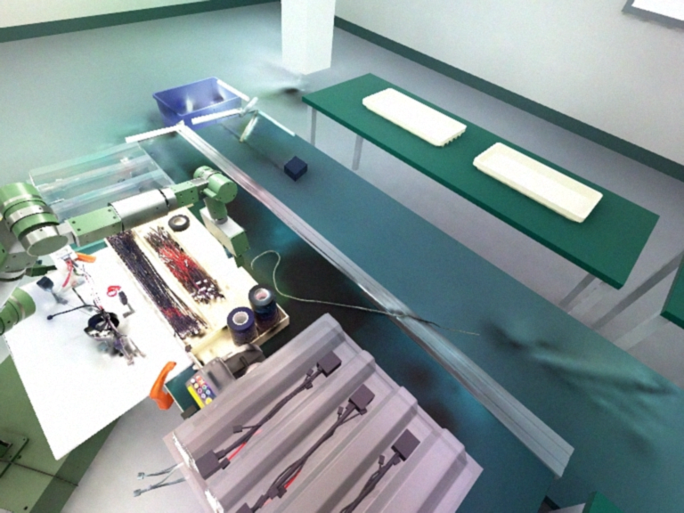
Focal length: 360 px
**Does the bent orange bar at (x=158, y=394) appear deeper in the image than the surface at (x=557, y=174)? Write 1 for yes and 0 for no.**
0

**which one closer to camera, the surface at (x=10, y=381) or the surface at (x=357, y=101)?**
It's the surface at (x=10, y=381).

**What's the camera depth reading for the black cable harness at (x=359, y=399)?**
Estimated at 0.83 m.

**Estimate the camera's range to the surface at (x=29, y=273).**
1.66 m from the camera.

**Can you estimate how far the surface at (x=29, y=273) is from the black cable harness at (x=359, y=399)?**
About 1.72 m, straight-line.

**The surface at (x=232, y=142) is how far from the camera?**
Looks like 2.17 m.

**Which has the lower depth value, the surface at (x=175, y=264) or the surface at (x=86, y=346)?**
It's the surface at (x=86, y=346).

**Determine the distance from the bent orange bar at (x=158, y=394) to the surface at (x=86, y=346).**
Looks like 0.29 m.

